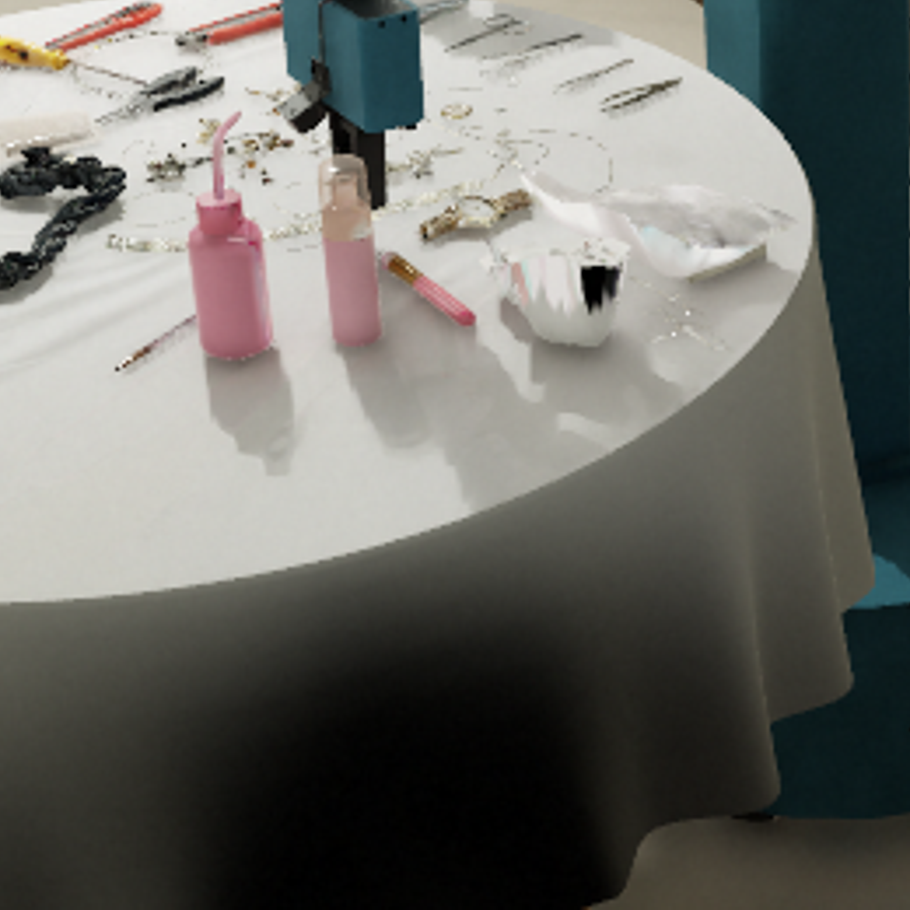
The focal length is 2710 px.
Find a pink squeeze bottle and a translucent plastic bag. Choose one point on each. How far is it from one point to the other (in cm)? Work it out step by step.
Pink squeeze bottle: pixel (239, 295), depth ~ 181.7 cm
Translucent plastic bag: pixel (645, 225), depth ~ 178.9 cm
Offset in the image plane ~ 27.1 cm
Depth offset = 181.7 - 178.9 = 2.8 cm
Straight-line distance = sqrt(offset in the image plane**2 + depth offset**2) = sqrt(27.1**2 + 2.8**2) = 27.2 cm
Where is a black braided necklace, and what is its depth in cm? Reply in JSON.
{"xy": [12, 187], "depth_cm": 211.0}
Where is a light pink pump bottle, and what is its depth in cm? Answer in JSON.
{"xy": [341, 264], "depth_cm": 181.1}
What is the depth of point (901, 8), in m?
2.358
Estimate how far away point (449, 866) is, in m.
1.702
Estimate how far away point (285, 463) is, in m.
1.709
